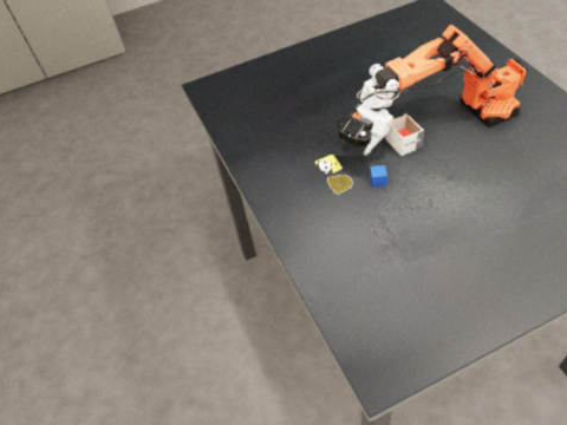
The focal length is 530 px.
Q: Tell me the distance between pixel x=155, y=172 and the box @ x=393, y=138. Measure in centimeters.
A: around 132 centimeters
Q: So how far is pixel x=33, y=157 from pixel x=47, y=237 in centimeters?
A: around 48 centimeters
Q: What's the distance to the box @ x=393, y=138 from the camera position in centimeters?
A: around 110 centimeters
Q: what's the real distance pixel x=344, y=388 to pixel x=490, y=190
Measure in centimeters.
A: around 80 centimeters
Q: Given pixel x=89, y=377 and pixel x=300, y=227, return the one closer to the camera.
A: pixel x=300, y=227
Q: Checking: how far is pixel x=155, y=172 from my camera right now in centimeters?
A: around 218 centimeters
